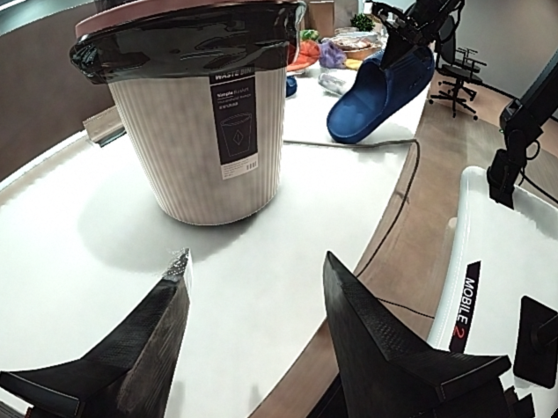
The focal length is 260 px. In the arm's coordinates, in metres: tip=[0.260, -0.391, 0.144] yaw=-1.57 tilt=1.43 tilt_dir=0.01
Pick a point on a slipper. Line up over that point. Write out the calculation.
Slipper: pixel (401, 88)
Going straight down, the gripper lands at: (265, 352)
Error right in the picture ≈ 0.258 m
Error up in the picture ≈ 0.331 m
Picture right, in the arm's axes = (cos(yaw), sin(yaw)) = (cos(-1.57), sin(-1.57)) = (0.001, -1.000)
Picture up, in the arm's axes = (-sin(yaw), cos(yaw)) = (1.000, 0.001)
Move = error right × picture right + error up × picture up = 0.258 × (0.001, -1.000) + 0.331 × (1.000, 0.001) = (0.331, -0.258) m
Target = tip + move = (0.260, -0.391) + (0.331, -0.258) = (0.591, -0.649) m
Length of the move = √(0.331² + (-0.258)²) = 0.420 m
Lined up to begin with (within 0.02 m)? 0.420 ≥ 0.02, so no
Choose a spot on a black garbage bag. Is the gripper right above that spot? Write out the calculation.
Black garbage bag: pixel (240, 49)
Going straight down, the gripper lands at: (265, 352)
Error right in the picture ≈ -0.004 m
Error up in the picture ≈ 0.141 m
Picture right, in the arm's axes = (cos(yaw), sin(yaw)) = (cos(-1.57), sin(-1.57)) = (0.001, -1.000)
Picture up, in the arm's axes = (-sin(yaw), cos(yaw)) = (1.000, 0.001)
Move = error right × picture right + error up × picture up = -0.004 × (0.001, -1.000) + 0.141 × (1.000, 0.001) = (0.141, 0.004) m
Target = tip + move = (0.260, -0.391) + (0.141, 0.004) = (0.401, -0.387) m
Length of the move = √(0.141² + 0.004²) = 0.141 m
Lined up (within 0.02 m)? 0.141 ≥ 0.02, so no
